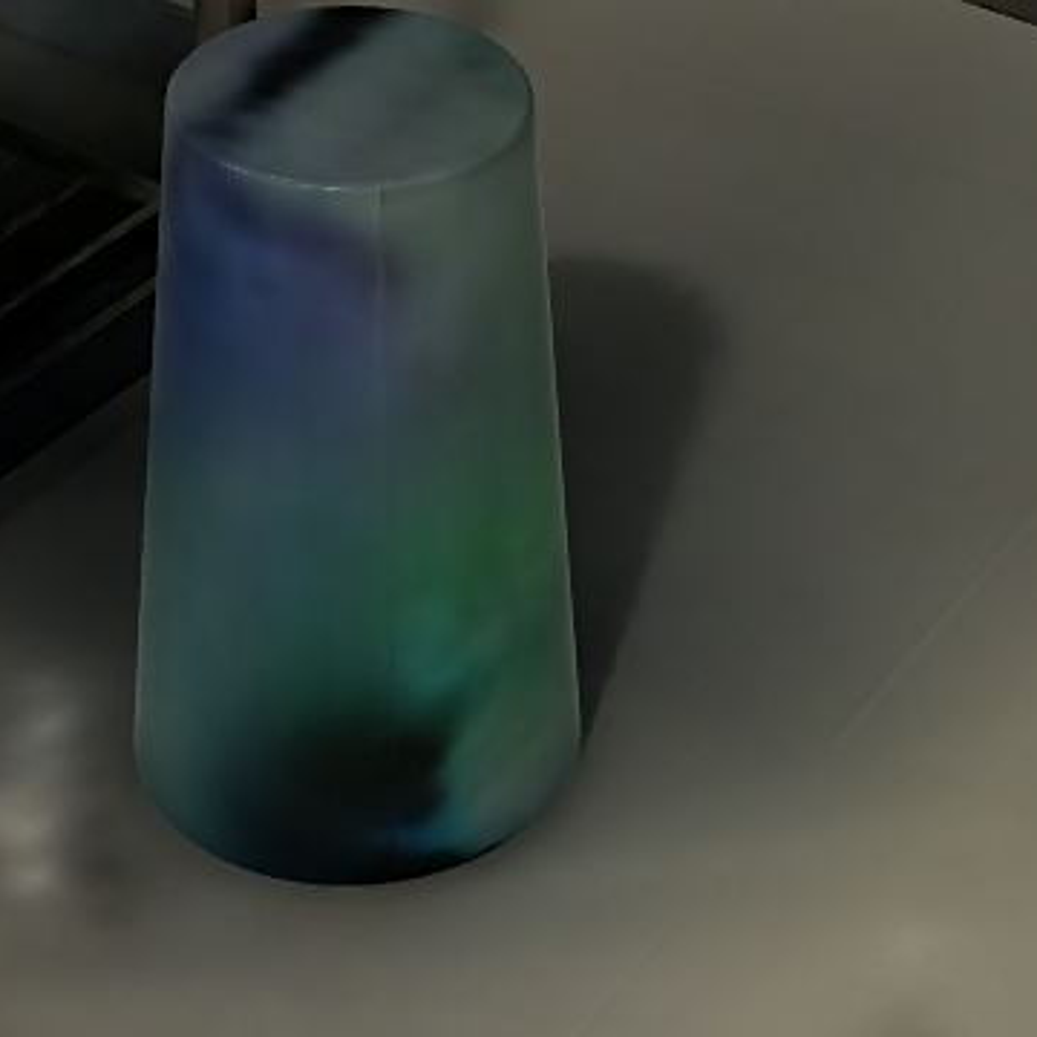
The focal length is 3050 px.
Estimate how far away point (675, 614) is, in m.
0.602
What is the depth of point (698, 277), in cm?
69.9
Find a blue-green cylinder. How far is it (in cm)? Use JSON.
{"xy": [370, 612], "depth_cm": 50.5}
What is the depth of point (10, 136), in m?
0.644
